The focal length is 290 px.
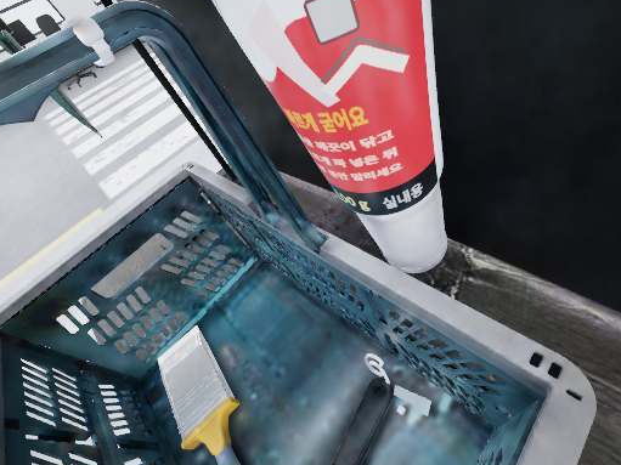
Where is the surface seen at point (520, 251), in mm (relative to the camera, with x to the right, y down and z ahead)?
(178, 16, 230)

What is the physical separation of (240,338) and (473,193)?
262 mm

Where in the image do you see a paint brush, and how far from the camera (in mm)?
[207,419], 250 mm

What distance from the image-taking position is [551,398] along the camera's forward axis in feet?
0.27

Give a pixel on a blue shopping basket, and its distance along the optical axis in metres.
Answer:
(321, 340), 0.272 metres

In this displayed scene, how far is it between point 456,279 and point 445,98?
164 millimetres

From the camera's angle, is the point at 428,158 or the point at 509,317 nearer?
the point at 428,158

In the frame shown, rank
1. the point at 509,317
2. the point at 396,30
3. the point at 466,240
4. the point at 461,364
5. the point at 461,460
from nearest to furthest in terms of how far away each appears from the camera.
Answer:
1. the point at 396,30
2. the point at 461,364
3. the point at 461,460
4. the point at 509,317
5. the point at 466,240

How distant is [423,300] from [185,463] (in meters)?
0.26

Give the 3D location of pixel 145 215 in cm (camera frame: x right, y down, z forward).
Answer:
(-14.0, -1.5, 25.8)

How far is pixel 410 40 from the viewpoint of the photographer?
0.05 m

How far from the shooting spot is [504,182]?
194 millimetres

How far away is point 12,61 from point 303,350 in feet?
0.85

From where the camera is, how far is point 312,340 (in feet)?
0.90

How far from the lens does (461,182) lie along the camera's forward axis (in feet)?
0.73

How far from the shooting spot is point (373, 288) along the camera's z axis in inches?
5.40

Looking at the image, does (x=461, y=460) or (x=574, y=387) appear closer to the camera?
(x=574, y=387)

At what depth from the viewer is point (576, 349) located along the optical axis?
0.653ft

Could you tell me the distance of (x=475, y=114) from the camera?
174mm
